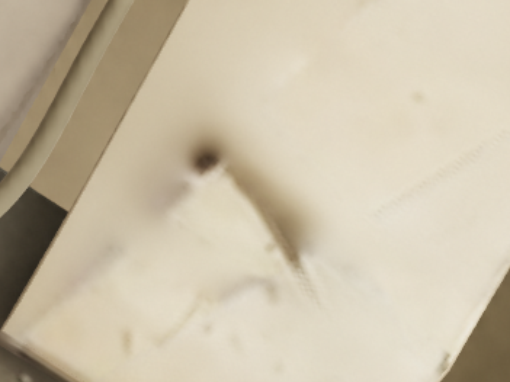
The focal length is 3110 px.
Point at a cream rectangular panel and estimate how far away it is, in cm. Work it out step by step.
Pixel: (378, 141)
Edges: (148, 68), (502, 280)
Size in pixels = √((502 − 148)² + (280 − 68)²) = 413 px
True size ≈ 11.7 cm
Distance from the camera = focal length × true size ÷ size in pixels = 3110 × 11.7 ÷ 413 = 88.1 cm
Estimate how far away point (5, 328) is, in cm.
85.7
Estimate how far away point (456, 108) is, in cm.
89.4
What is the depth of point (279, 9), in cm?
89.1
